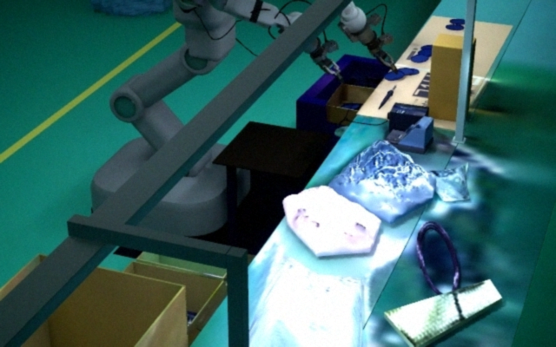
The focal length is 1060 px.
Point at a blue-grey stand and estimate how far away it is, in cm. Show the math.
Position in the image: (408, 142)
Opposite edges: (392, 129), (433, 137)
Size in the image = sqrt((433 - 392)^2 + (137 - 129)^2) = 42 px
True size: about 15.3 cm
Depth = focal length * true size / size in the image = 1060 * 15.3 / 42 = 386.1 cm
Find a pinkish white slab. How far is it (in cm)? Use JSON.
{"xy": [318, 219], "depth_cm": 313.8}
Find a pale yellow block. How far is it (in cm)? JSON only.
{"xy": [423, 328], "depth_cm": 274.4}
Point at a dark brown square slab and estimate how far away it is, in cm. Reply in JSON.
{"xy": [262, 140], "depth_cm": 437.3}
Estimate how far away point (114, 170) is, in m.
4.514
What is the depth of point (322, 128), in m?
4.792
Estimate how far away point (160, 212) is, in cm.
434.7
